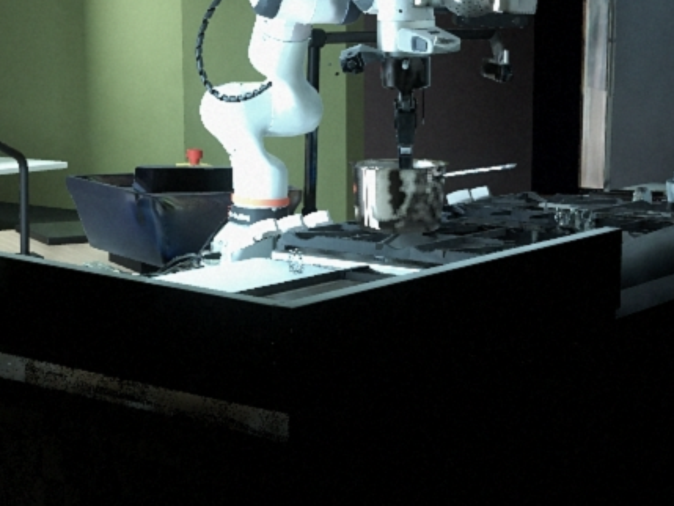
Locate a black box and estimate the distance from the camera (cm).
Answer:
(200,178), 307.3 cm

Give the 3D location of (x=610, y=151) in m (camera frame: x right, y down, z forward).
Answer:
(0.676, -0.251, 3.486)

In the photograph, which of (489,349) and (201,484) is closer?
(201,484)

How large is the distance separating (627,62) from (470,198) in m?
0.851

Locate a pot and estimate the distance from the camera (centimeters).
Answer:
(418, 195), 221.9 centimeters

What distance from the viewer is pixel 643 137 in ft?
11.234

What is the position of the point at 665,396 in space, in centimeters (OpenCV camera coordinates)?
(49.3, 21.6, 211.2)

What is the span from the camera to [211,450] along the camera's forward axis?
144.8 centimetres

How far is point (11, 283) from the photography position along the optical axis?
1.615 metres

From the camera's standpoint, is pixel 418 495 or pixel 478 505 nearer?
pixel 418 495

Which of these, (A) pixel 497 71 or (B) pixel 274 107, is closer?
(B) pixel 274 107

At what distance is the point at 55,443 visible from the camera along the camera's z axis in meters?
1.605

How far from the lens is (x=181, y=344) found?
1453 millimetres

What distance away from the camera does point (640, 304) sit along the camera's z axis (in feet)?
6.782

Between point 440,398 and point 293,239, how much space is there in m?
0.714

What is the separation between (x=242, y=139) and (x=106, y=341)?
1.293 m

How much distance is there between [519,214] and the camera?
254.3 cm

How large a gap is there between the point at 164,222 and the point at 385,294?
59.72 inches

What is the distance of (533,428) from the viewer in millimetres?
1758
